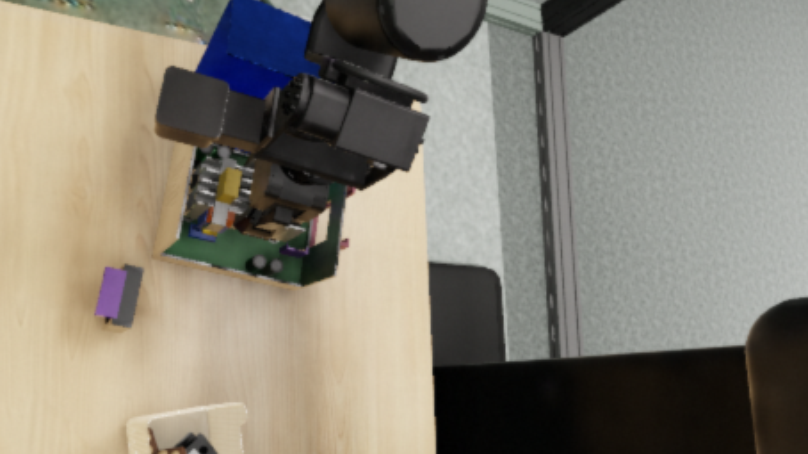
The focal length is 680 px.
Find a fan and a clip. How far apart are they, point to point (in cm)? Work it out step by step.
Fan: pixel (113, 287), depth: about 60.5 cm
Clip: pixel (219, 216), depth: about 63.0 cm
Gap in the image plane: about 11.2 cm
Depth gap = 63.0 - 60.5 = 2.5 cm
Distance = sqrt(gap in the image plane^2 + depth gap^2) = sqrt(11.2^2 + 2.5^2) = 11.5 cm
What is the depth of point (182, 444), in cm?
65.0
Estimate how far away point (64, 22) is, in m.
0.687
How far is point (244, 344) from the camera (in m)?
0.712
